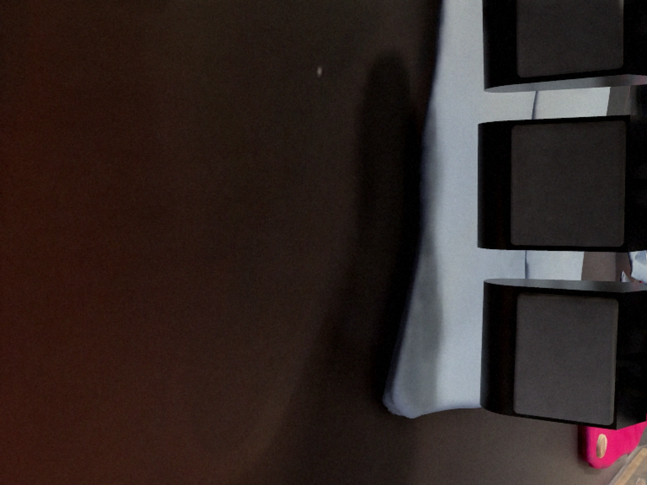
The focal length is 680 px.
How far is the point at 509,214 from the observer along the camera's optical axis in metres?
0.151

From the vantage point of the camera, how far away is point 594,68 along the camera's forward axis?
0.138 meters

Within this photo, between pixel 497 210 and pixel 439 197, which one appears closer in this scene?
pixel 497 210

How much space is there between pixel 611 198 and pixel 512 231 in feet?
0.069

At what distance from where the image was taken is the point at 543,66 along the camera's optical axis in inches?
5.59

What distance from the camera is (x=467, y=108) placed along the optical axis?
0.189 meters

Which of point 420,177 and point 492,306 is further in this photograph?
point 420,177

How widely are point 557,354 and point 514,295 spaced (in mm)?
15

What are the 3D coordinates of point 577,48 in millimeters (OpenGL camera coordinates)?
(52, 40, -139)

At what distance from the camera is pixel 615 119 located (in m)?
0.142

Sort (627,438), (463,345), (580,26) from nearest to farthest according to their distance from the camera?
(580,26) < (463,345) < (627,438)

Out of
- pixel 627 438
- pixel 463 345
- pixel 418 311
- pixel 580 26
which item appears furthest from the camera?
pixel 627 438

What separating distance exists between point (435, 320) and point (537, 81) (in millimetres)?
69

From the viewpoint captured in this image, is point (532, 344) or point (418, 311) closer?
point (532, 344)

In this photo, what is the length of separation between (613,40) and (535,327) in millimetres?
60

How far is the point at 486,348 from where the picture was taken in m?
0.153

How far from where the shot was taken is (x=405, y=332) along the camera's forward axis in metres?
0.173

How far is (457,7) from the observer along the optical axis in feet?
0.585

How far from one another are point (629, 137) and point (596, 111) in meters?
0.129

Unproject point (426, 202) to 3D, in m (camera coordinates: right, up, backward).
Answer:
(0.027, 0.010, -0.178)

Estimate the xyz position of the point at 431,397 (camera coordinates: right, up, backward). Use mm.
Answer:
(29, -42, -184)

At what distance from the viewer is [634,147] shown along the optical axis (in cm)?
14.3
